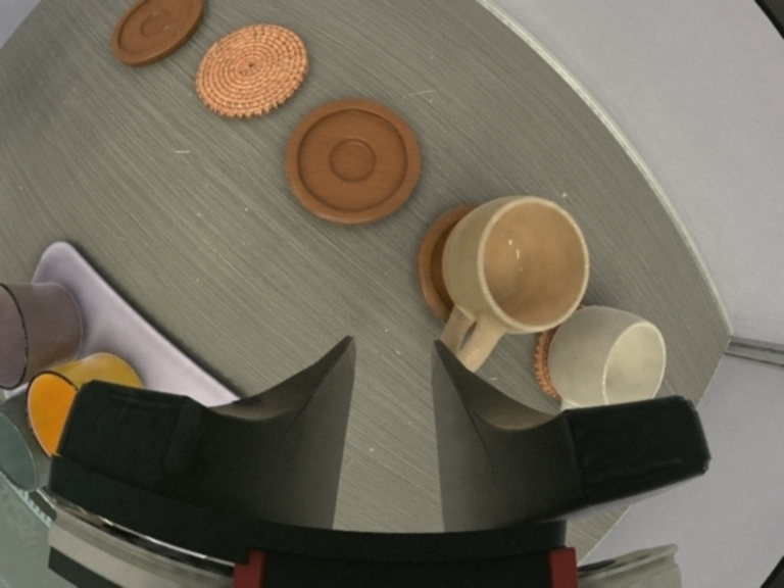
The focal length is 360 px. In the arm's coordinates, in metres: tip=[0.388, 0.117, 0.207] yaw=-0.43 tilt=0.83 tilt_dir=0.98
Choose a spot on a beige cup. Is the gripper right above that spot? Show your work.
Beige cup: pixel (515, 237)
Where the gripper would land: (362, 304)
Offset right in the image ≈ 0.126 m
Offset up in the image ≈ 0.058 m
Image right, in the arm's axes = (cos(yaw), sin(yaw)) = (cos(-0.43), sin(-0.43)) = (0.909, -0.417)
Image up, in the arm's axes = (-sin(yaw), cos(yaw)) = (0.417, 0.909)
Move = offset right · image right + offset up · image up = 0.126 · (0.909, -0.417) + 0.058 · (0.417, 0.909) = (0.139, 0.000) m
New position = tip + move = (0.388, 0.117) + (0.139, 0.000) = (0.527, 0.117) m
Length of the move = √(0.139² + 0.000²) = 0.139 m
Lined up (within 0.02 m)? 0.139 ≥ 0.02, so no
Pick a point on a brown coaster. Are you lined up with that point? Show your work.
Brown coaster: pixel (169, 27)
Where the gripper would land: (362, 304)
Offset right in the image ≈ -0.205 m
Offset up in the image ≈ 0.274 m
Image right, in the arm's axes = (cos(yaw), sin(yaw)) = (cos(-0.43), sin(-0.43)) = (0.909, -0.417)
Image up, in the arm's axes = (-sin(yaw), cos(yaw)) = (0.417, 0.909)
Move = offset right · image right + offset up · image up = -0.205 · (0.909, -0.417) + 0.274 · (0.417, 0.909) = (-0.072, 0.335) m
New position = tip + move = (0.388, 0.117) + (-0.072, 0.335) = (0.316, 0.452) m
Length of the move = √((-0.072)² + 0.335²) = 0.343 m
Lined up (within 0.02 m)? 0.343 ≥ 0.02, so no
